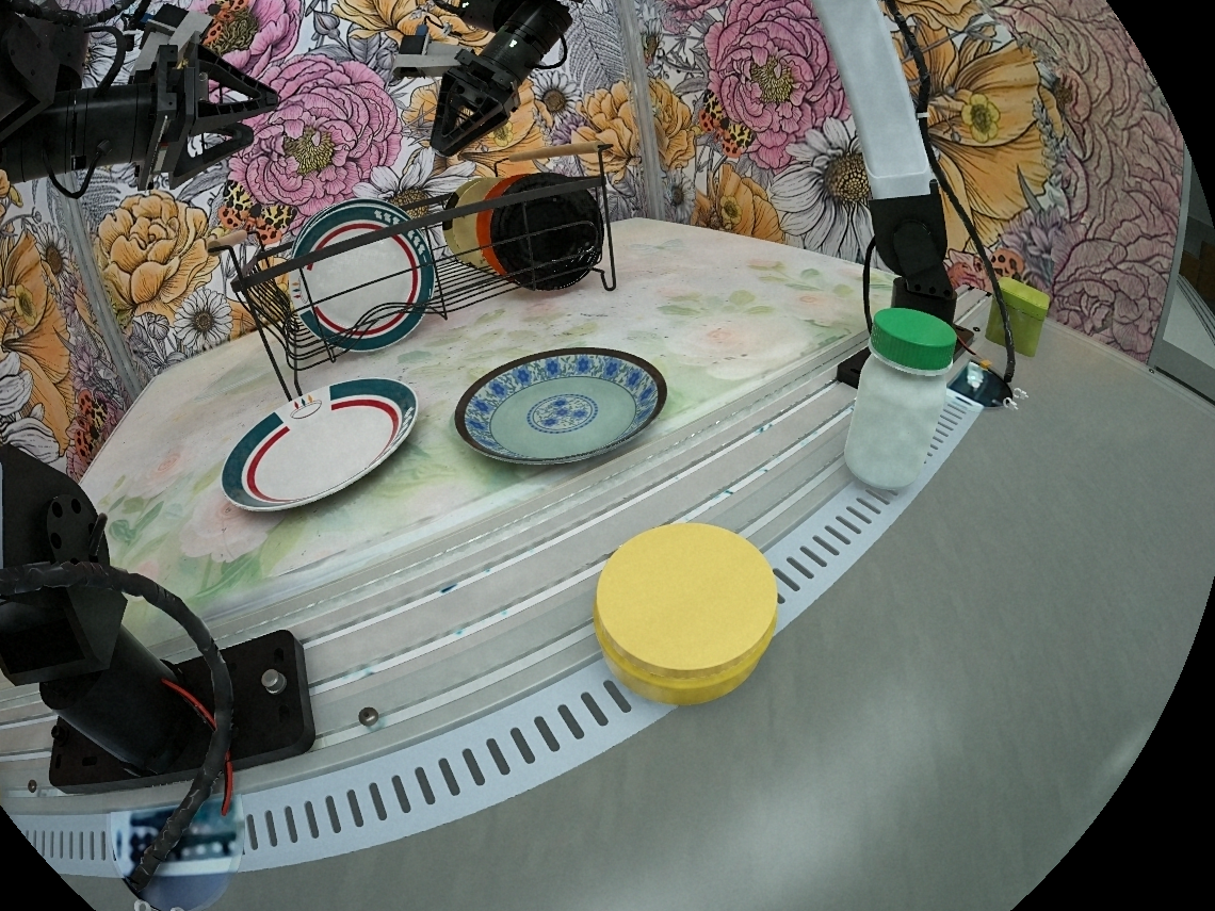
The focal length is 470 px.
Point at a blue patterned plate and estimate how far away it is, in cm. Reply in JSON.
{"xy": [616, 406], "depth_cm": 33.9}
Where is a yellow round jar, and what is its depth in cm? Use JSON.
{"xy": [705, 685], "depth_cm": 14.1}
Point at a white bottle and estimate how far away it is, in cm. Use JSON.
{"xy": [887, 411], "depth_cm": 20.1}
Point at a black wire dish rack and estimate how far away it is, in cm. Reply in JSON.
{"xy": [583, 148], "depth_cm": 53.8}
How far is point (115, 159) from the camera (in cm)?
18.3
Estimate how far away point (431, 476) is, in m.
0.309
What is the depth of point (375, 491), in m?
0.303
